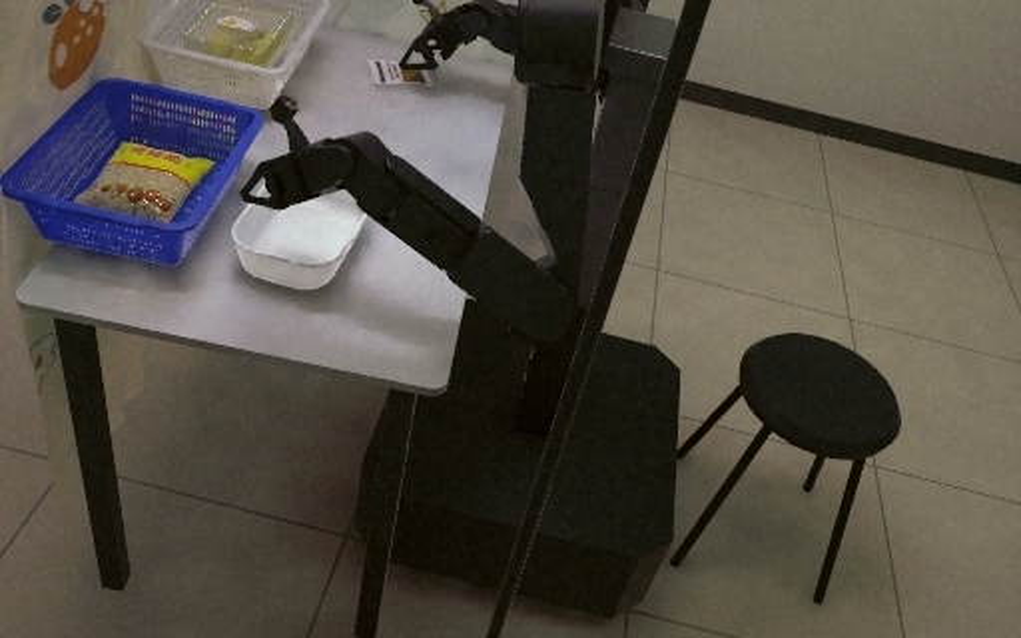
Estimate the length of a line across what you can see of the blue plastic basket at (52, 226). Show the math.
Physical size ≈ 28.0 cm
Edge pixels: (30, 146), (227, 190)
Size in pixels = √((227 - 30)² + (190 - 146)²) = 202 px
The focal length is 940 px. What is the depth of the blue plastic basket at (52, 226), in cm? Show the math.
Distance from the camera = focal length × physical size / size in pixels = 940 × 28.0 / 202 = 130.3 cm
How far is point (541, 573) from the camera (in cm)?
179.6
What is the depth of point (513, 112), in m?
2.078
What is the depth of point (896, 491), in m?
2.325
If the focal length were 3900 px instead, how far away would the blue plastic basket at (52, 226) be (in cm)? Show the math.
Distance from the camera = focal length × physical size / size in pixels = 3900 × 28.0 / 202 = 540.6 cm
